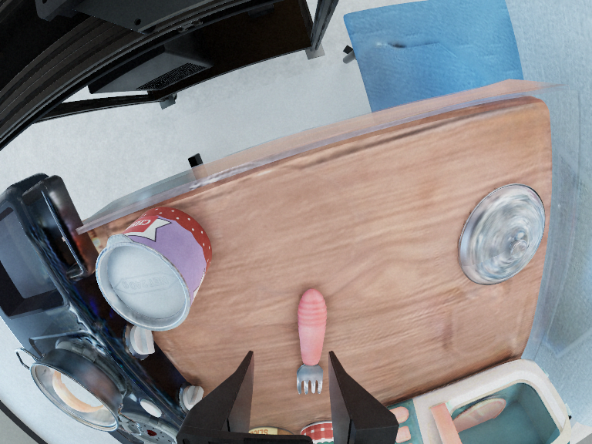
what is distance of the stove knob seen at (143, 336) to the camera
9.1 inches.
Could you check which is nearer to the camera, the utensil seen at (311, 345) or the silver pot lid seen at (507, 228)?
The silver pot lid.
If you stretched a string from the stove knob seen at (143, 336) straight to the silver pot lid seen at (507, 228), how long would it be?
12.2 inches.
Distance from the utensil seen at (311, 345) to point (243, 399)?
3.7 inches.
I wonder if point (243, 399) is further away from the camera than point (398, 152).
No.
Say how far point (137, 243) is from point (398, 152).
6.6 inches.
